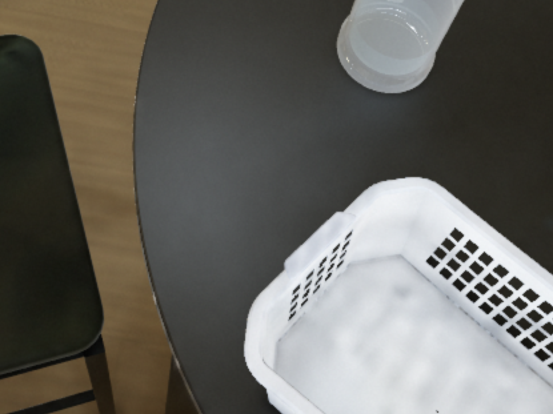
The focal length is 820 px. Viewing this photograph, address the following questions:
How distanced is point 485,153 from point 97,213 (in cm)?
89.1

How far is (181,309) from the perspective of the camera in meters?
0.643

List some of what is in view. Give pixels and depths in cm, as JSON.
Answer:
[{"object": "black chair", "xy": [9, 238], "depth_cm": 95.1}, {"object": "white plastic basket", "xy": [492, 413], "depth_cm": 64.2}]

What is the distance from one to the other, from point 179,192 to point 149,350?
0.759 metres

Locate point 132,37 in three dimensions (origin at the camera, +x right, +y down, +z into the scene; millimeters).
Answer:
(-286, -336, 1630)

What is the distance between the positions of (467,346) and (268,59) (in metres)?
0.308

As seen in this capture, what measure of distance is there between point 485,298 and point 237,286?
0.639 ft

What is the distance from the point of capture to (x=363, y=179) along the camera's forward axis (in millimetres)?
712

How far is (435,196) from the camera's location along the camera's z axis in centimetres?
59.4

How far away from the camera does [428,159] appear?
0.730m

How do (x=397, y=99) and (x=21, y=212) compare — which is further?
(x=21, y=212)

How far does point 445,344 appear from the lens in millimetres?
659

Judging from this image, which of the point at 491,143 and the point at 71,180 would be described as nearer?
the point at 491,143

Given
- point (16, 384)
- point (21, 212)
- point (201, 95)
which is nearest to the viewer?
point (201, 95)

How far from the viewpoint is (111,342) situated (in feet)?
4.539

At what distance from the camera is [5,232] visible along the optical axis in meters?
0.953

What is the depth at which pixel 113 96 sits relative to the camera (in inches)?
61.85

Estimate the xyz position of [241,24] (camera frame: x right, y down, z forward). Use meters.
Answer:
(-0.032, -0.170, 0.760)
